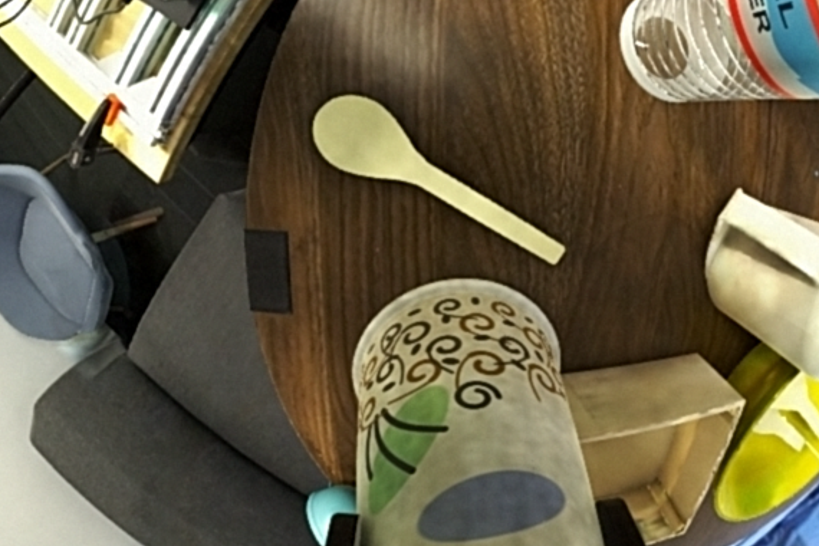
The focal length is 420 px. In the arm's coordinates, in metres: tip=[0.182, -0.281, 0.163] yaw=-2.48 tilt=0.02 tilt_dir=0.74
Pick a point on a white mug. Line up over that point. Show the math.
White mug: pixel (801, 288)
Spot straight below the gripper: (453, 304)
Gap right in the picture ≈ 0.167 m
Gap up in the picture ≈ 0.034 m
Picture right, in the arm's axes = (cos(yaw), sin(yaw)) = (cos(-2.48), sin(-2.48)) = (-0.789, -0.614)
Picture up, in the arm's axes = (-sin(yaw), cos(yaw)) = (0.614, -0.789)
Move = gap right × picture right + gap up × picture up = 0.167 × (-0.789, -0.614) + 0.034 × (0.614, -0.789) = (-0.111, -0.129) m
Target = tip + move = (0.182, -0.281) + (-0.111, -0.129) = (0.071, -0.410) m
Distance to move = √((-0.111)² + (-0.129)²) = 0.170 m
Lined up before the move (within 0.02 m)? 0.170 ≥ 0.02, so no
